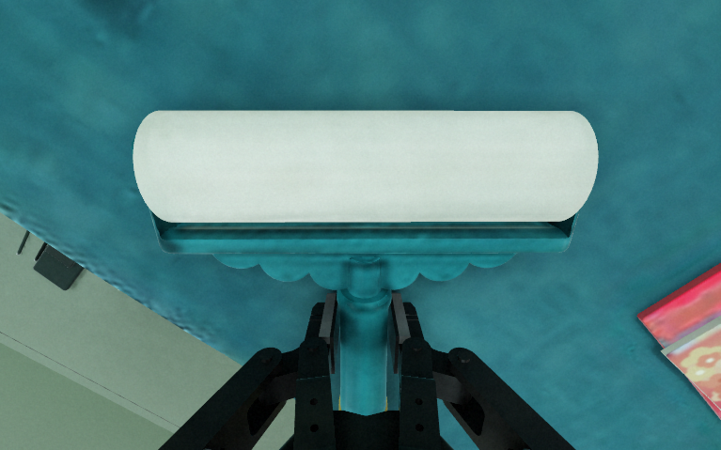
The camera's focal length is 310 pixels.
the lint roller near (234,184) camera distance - 4.2 in
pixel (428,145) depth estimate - 4.2 in
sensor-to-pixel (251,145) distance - 4.2 in
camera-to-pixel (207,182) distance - 4.2 in
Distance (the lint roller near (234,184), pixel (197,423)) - 3.1 in
